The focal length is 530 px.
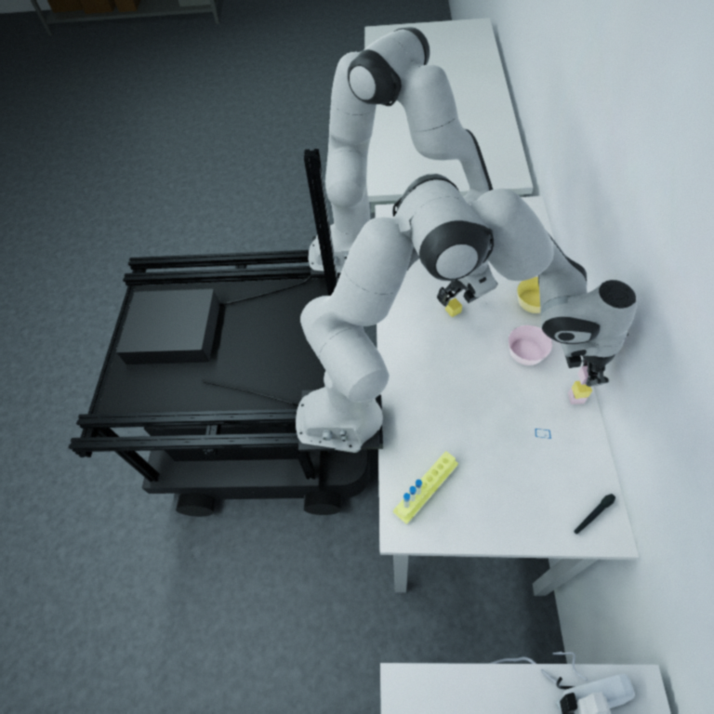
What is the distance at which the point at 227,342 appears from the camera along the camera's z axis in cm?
162.2

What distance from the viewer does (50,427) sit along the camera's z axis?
2.352 metres

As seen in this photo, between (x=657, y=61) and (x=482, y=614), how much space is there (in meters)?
1.683

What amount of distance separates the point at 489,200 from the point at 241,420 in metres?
0.900

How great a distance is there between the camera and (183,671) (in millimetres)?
1800

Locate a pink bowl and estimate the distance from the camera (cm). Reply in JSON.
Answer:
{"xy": [528, 350], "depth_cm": 150.2}

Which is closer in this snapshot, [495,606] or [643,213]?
[643,213]

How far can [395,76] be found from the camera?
1.085m

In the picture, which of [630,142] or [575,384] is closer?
[630,142]

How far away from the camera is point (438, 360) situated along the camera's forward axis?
1510 mm

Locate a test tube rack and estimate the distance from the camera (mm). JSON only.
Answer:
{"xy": [436, 472], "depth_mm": 1317}

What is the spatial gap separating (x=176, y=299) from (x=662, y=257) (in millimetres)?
1309

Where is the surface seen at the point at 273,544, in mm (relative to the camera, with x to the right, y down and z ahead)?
(-317, 713, 2009)

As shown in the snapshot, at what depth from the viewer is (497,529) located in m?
1.247

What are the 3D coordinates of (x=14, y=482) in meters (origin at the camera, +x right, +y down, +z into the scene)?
(-1.440, 0.529, 2.219)

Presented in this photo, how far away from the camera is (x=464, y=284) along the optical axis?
1.380 m

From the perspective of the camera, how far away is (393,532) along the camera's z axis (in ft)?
4.133

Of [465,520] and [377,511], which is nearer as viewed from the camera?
[465,520]

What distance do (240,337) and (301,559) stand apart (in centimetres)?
89.8
